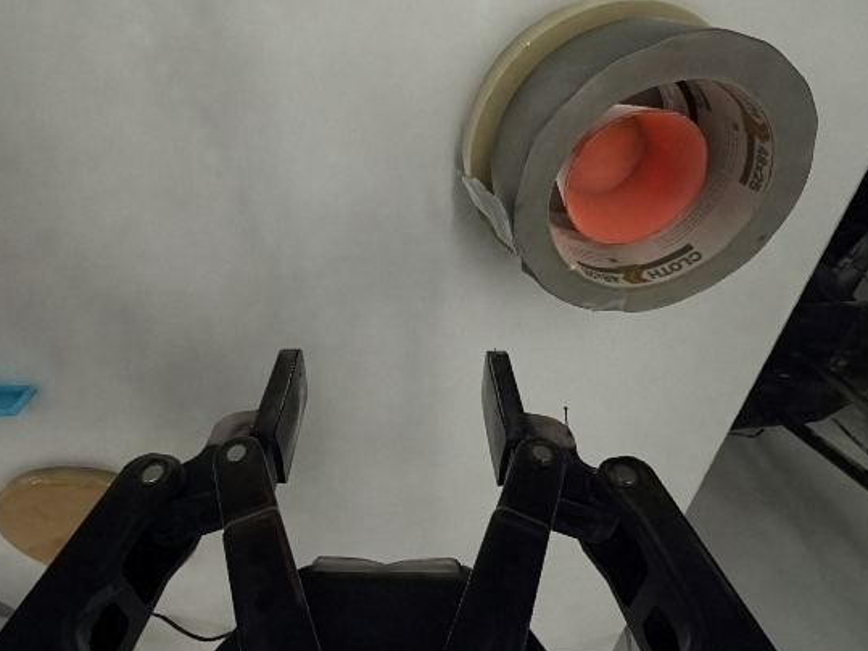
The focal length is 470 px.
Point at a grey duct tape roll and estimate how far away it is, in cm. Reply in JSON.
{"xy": [595, 65], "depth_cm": 14.6}
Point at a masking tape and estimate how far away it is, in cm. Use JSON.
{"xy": [533, 39], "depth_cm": 17.9}
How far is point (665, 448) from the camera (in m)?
0.363
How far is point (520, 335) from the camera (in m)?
0.296
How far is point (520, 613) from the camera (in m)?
0.081
